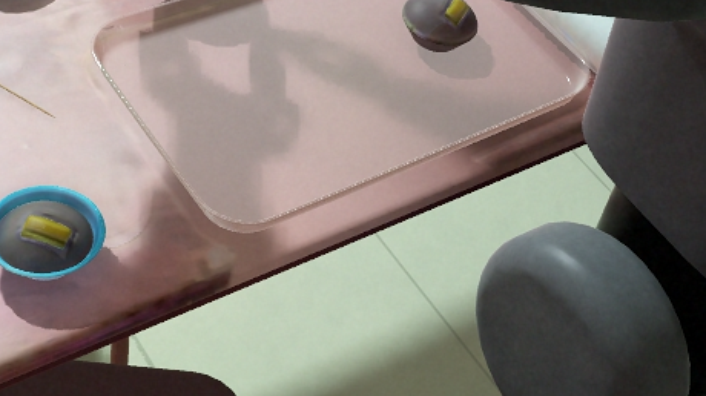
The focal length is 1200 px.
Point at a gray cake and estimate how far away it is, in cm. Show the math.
Pixel: (444, 29)
Opposite edges: (410, 33), (467, 5)
Size in pixels = √((467 - 410)² + (33 - 5)²) = 64 px
Real size ≈ 5.3 cm
Depth = focal length × real size / size in pixels = 1200 × 5.3 / 64 = 99.4 cm
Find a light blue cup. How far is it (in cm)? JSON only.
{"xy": [29, 194], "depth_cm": 79.2}
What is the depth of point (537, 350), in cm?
68.9
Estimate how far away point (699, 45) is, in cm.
57.0
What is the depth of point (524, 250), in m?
0.680
